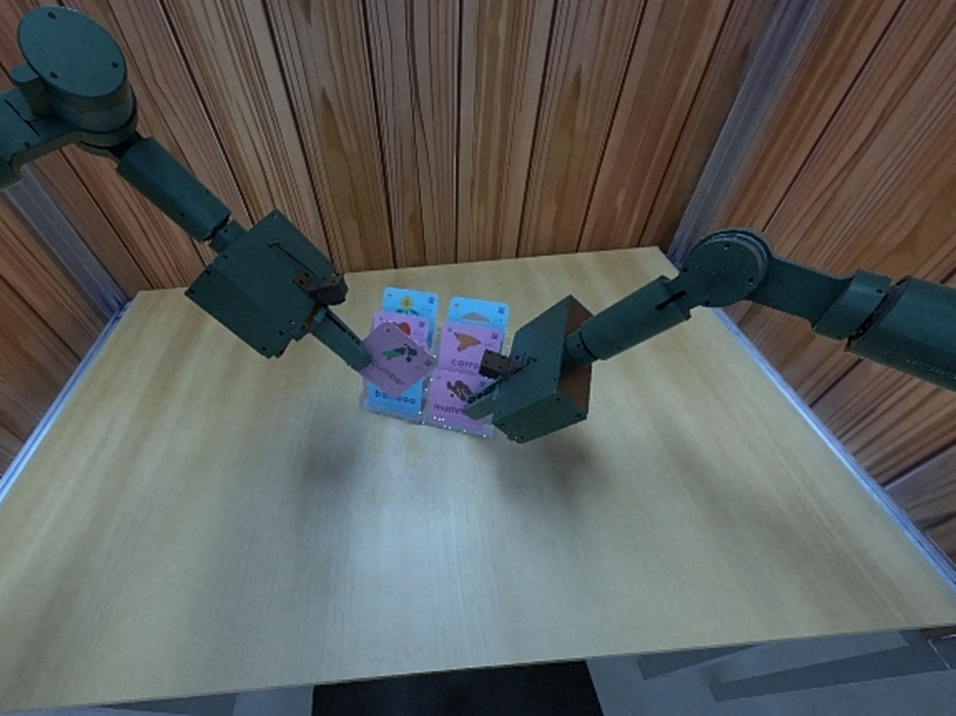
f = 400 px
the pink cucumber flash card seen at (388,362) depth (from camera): 462 millimetres
